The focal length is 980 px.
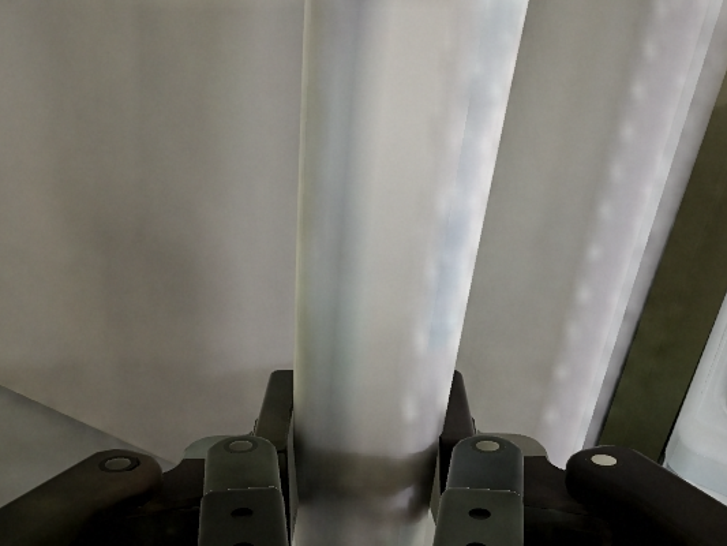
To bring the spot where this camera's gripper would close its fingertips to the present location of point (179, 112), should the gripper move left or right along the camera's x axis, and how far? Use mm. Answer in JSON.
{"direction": "left", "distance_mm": 40}

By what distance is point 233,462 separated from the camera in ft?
0.524

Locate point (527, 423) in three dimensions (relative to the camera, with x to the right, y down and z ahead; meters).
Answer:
(0.038, 0.035, 0.226)

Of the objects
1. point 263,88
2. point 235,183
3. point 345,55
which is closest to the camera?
point 345,55

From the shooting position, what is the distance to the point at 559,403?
0.712 feet

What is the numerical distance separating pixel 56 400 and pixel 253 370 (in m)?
0.101

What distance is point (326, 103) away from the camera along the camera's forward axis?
0.421 ft

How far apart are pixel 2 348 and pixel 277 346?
0.398 ft

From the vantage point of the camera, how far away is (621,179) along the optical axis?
0.170 metres

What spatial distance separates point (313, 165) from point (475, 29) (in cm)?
3.4

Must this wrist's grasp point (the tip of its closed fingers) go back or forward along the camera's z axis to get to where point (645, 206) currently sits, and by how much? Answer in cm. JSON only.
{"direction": "back", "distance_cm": 3.2}

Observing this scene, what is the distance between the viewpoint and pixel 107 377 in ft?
0.997

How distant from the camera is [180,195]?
0.228 meters

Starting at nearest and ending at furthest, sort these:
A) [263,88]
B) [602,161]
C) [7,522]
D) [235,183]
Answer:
[7,522] < [602,161] < [263,88] < [235,183]

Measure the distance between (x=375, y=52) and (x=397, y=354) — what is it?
5.1 centimetres

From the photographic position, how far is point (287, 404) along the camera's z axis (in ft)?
0.621

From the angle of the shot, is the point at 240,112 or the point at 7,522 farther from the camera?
the point at 240,112

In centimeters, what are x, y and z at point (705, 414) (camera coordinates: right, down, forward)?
(23.4, 9.7, 66.9)

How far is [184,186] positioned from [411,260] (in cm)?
10.0

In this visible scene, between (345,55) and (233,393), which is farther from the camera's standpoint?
(233,393)

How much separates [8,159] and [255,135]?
0.082 meters

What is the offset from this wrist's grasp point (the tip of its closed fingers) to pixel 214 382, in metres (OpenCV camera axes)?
(-0.043, 0.001, 0.065)

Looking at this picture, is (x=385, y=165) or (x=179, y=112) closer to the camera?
(x=385, y=165)

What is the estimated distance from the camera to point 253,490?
0.467 ft

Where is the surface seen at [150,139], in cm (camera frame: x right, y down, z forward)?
(-4.7, -3.0, 21.9)

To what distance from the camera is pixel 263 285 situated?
0.236m

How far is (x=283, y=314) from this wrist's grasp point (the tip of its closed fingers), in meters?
0.040
